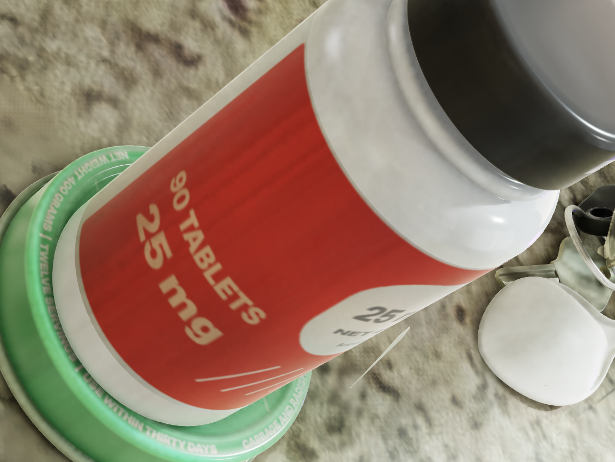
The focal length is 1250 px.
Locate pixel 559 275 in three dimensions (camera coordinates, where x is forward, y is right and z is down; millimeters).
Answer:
(372, 75, 13)

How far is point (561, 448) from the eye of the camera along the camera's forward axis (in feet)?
1.125

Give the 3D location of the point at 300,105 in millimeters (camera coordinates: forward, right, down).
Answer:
(185, -1, -19)

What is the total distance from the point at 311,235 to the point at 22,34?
11.8 centimetres

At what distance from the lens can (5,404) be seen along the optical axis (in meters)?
0.233

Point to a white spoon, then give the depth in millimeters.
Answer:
(544, 361), 339 millimeters

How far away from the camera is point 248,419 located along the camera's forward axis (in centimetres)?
25.1

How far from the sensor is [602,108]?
0.176 meters

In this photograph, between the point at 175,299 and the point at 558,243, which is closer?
the point at 175,299

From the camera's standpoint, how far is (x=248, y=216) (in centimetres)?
19.4

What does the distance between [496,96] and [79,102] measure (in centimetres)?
13.4

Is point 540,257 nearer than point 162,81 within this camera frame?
No

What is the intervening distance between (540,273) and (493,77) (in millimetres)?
206

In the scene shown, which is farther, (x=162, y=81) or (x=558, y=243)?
(x=558, y=243)

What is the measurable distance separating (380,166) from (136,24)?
142mm

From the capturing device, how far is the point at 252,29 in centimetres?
33.4

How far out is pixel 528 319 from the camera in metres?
0.341

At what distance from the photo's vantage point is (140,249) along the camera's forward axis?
0.211 metres
